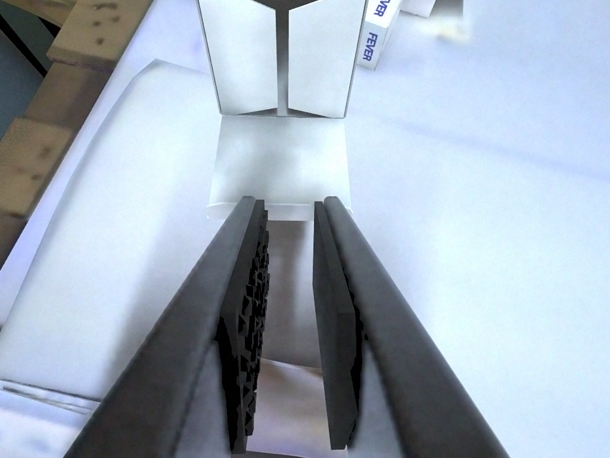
### Need depth of point (153, 238) from the camera. Use mm.
237 millimeters.

### Need depth of point (136, 89) from the camera. Use mm.
268 millimeters.

### Need depth of point (18, 398) from the camera. Use mm.
193 millimeters.

### Need depth of point (476, 290) from the camera. Use mm.
240 millimeters.

### Need depth of point (100, 162) from the camera. Use mm.
245 millimeters.

### Need depth of point (500, 339) from the camera. Use mm.
230 millimeters.

